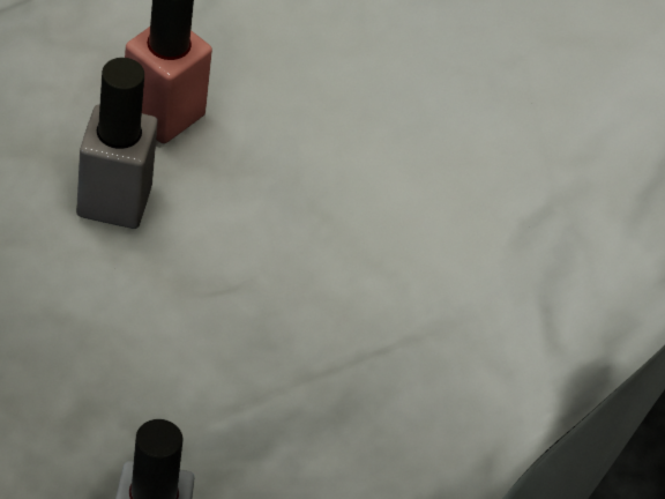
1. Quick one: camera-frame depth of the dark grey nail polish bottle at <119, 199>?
1167 millimeters
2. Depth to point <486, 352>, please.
1160 millimeters
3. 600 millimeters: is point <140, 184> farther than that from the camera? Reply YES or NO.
YES
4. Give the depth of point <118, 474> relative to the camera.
1105 millimeters
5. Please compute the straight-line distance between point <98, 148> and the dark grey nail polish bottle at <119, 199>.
27 millimeters
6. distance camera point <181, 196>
1194 millimeters
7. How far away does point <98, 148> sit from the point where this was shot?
1150 millimeters
